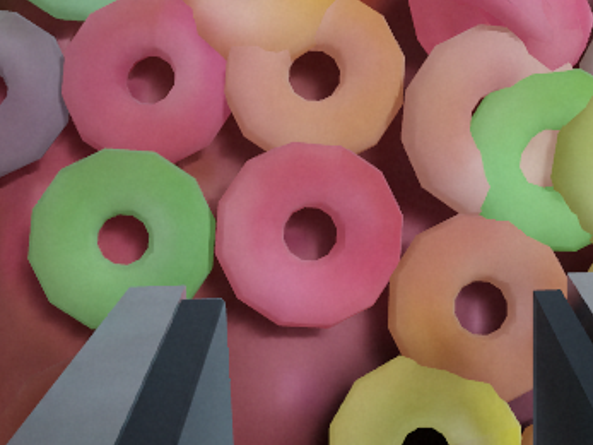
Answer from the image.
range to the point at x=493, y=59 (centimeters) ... 10.2
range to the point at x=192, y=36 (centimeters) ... 10.9
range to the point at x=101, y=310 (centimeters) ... 10.6
